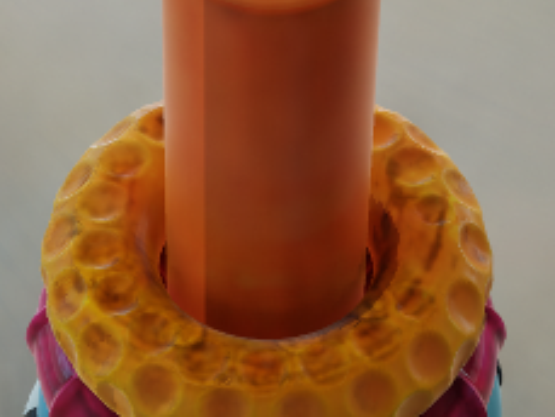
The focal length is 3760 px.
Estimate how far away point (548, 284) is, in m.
0.852
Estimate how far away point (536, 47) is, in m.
0.896
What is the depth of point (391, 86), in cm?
89.1
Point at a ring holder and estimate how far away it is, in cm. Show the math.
Pixel: (289, 107)
Endpoints: (162, 92), (375, 92)
Size in pixels = 375 - 162 = 213 px
Physical size ≈ 3.9 cm
Distance from the camera = focal length · physical size / size in pixels = 3760 · 3.9 / 213 = 68.8 cm
